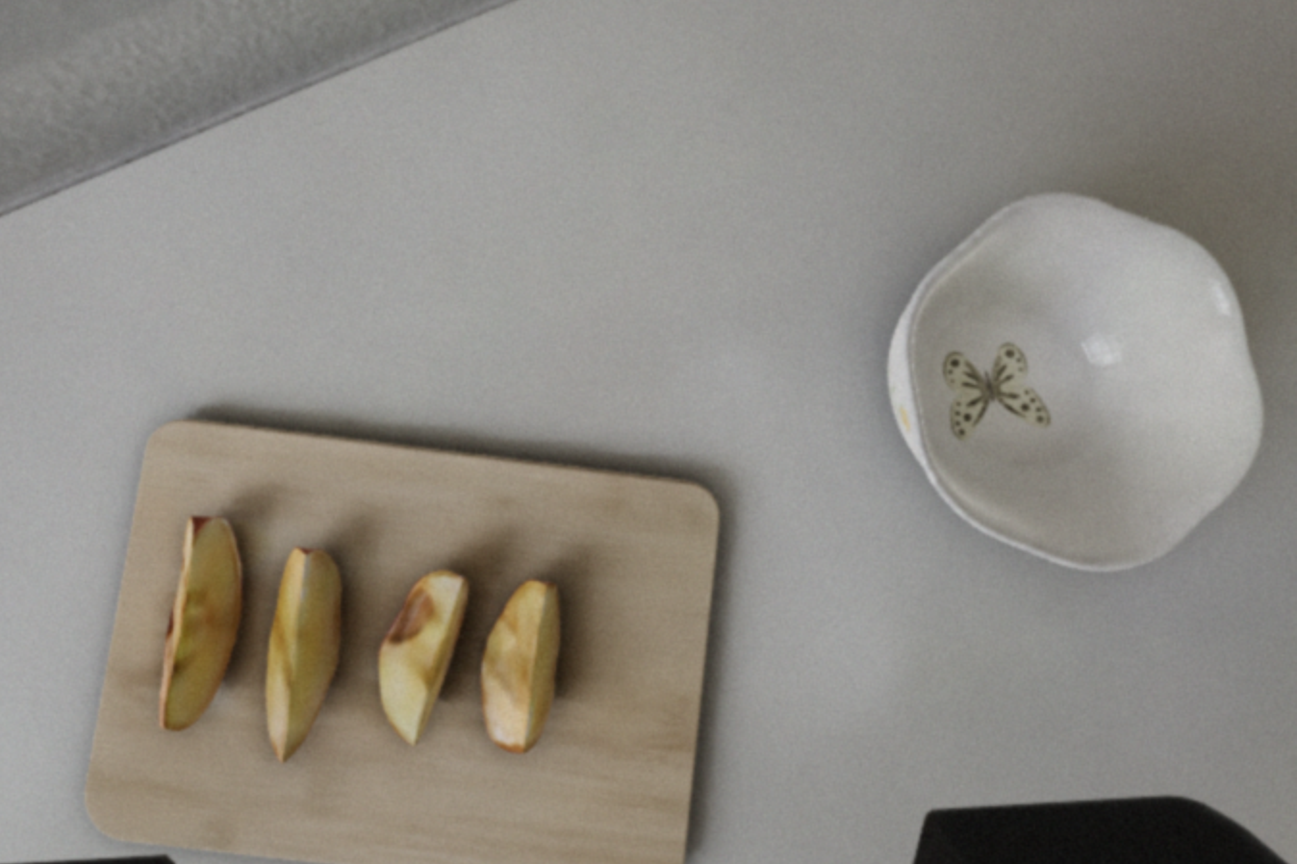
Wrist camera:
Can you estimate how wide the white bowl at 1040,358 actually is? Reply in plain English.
I'd put it at 12.5 cm.
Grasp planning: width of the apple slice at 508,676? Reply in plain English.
I'd estimate 2.7 cm.
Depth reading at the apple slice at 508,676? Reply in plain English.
24.9 cm.
